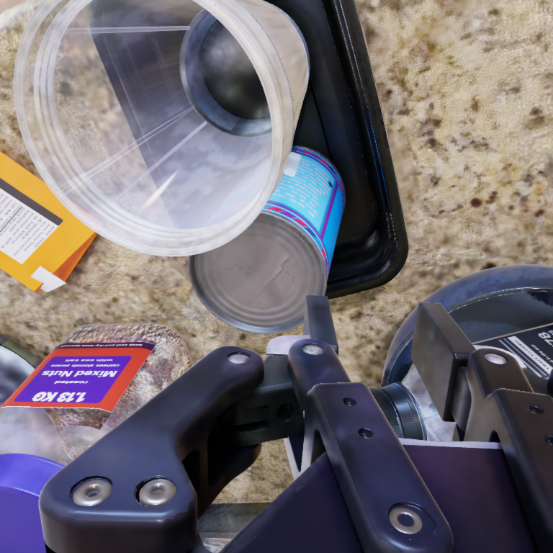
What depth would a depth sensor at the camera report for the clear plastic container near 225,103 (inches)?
about 12.7 in
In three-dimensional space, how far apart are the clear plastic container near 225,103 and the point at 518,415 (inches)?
about 11.0 in
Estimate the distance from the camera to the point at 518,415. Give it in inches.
about 3.6 in
